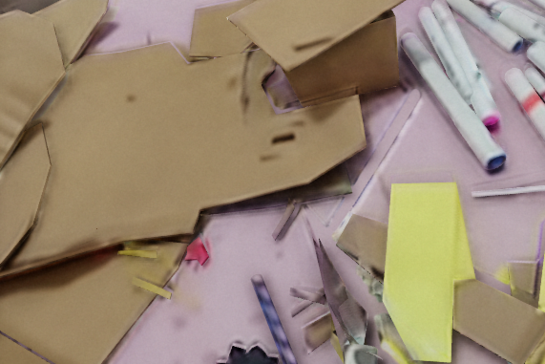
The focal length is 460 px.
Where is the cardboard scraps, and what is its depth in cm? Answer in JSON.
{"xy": [515, 338], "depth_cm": 24.8}
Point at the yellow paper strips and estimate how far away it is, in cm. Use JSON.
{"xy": [436, 238], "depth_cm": 28.9}
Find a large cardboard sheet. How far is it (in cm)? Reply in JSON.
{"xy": [141, 118], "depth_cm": 40.9}
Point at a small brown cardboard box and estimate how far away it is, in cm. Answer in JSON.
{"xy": [326, 33], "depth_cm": 32.7}
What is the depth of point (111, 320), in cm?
30.3
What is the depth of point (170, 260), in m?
0.323
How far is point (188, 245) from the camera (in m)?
0.330
